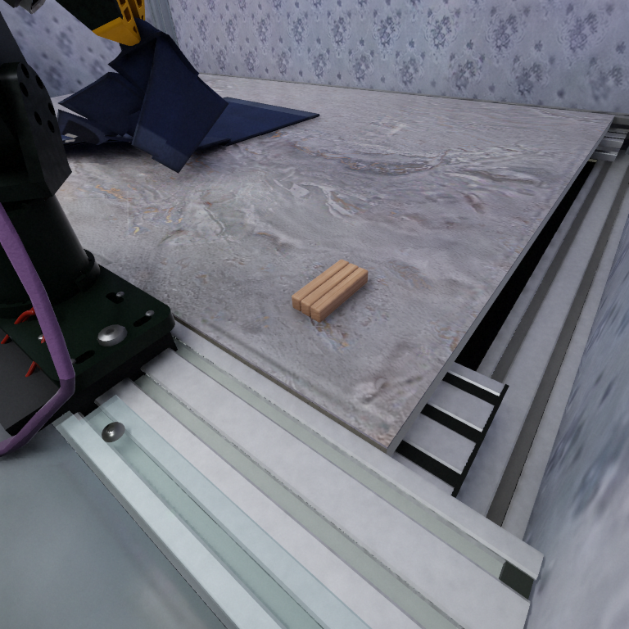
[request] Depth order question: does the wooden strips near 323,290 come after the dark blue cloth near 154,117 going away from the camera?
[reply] no
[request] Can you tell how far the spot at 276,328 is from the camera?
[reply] approximately 9.7 inches
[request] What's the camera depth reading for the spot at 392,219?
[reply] approximately 14.0 inches
